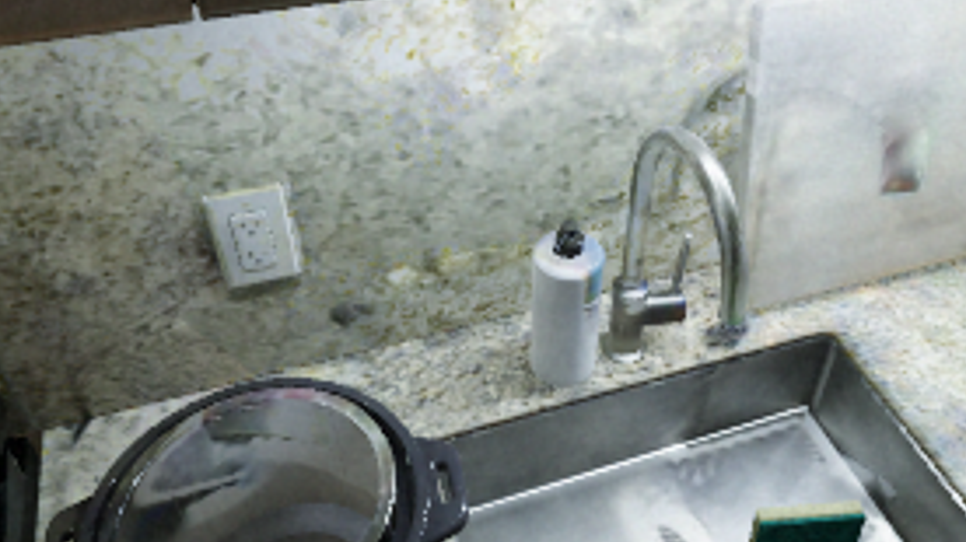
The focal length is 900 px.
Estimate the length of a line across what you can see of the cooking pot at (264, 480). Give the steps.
True size ≈ 20.2 cm
Edges: (102, 522), (391, 522)
Apparent size = 391 - 102 = 289 px
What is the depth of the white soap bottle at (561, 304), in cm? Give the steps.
True size ≈ 7.1 cm
Edges: (532, 304), (601, 304)
Apparent size = 601 - 532 = 69 px
Distance = focal length · true size / apparent size = 900 · 7.1 / 69 = 92.6 cm
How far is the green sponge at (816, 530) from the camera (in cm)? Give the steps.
True size ≈ 12.6 cm
Edges: (749, 536), (864, 526)
Apparent size = √((864 - 749)² + (536 - 526)²) = 115 px
Distance = focal length · true size / apparent size = 900 · 12.6 / 115 = 98.6 cm
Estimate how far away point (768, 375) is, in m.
1.11
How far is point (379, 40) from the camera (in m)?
0.80
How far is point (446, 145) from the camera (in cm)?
90.2
